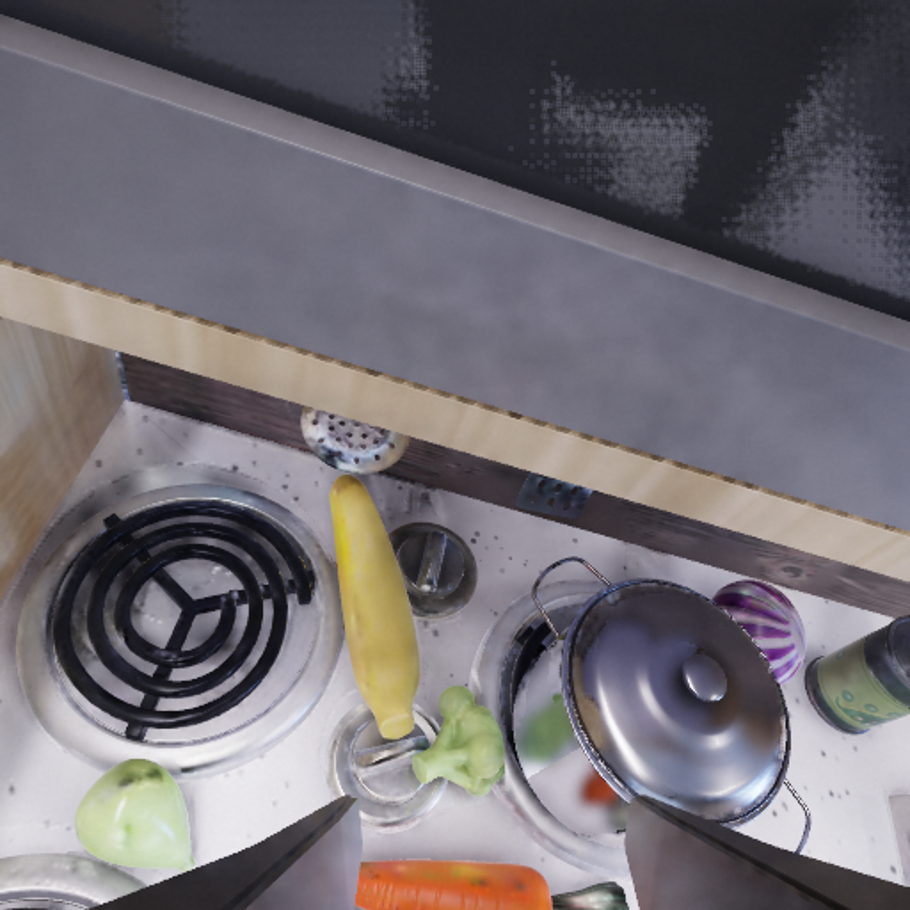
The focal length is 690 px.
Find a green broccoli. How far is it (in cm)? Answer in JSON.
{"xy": [480, 766], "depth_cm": 27.6}
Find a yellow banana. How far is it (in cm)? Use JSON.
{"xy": [365, 544], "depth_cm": 32.2}
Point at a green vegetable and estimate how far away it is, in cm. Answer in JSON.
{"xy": [105, 822], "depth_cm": 23.6}
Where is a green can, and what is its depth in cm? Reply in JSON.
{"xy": [859, 699], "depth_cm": 34.6}
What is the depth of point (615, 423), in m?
0.104
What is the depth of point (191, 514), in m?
0.325
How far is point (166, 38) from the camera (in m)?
0.076
